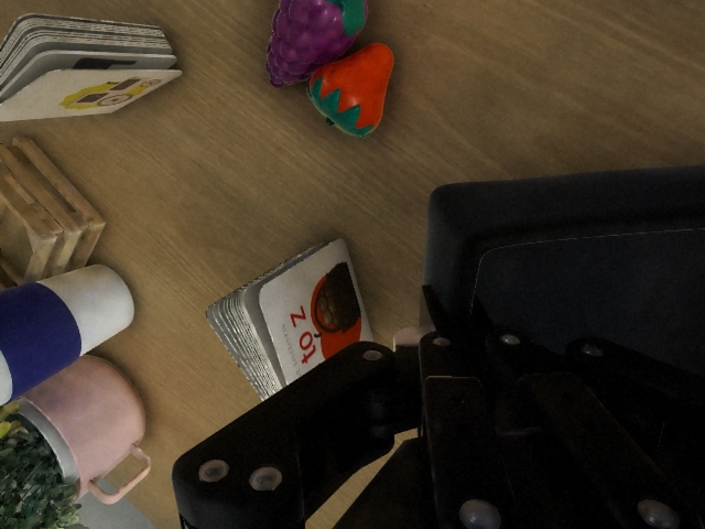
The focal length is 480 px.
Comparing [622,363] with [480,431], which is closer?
[480,431]

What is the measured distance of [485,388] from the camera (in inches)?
5.11

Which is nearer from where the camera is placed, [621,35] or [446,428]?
[446,428]

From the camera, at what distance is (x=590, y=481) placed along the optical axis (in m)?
0.076

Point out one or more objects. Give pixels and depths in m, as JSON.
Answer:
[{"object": "pink mug", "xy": [80, 417], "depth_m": 0.436}, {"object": "red strawberry toy", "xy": [365, 71], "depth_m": 0.258}, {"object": "white travel cup", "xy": [61, 321], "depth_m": 0.386}, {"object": "white book", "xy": [36, 76], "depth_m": 0.277}]

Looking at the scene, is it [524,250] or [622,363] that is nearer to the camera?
[622,363]

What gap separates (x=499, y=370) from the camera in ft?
0.380

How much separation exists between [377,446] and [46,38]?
27.6cm

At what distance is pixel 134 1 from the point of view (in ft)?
1.117

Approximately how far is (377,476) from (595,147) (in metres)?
0.224

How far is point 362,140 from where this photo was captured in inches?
11.87

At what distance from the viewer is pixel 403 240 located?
313 millimetres

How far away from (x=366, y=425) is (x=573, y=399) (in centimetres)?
5.0

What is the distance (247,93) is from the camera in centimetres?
32.6

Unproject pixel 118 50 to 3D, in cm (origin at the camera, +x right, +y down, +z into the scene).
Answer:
(-14.6, -13.4, 30.2)

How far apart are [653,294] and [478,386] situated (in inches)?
5.49

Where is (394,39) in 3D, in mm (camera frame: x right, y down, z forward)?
(24, -127, 273)

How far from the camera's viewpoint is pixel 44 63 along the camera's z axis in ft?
0.871
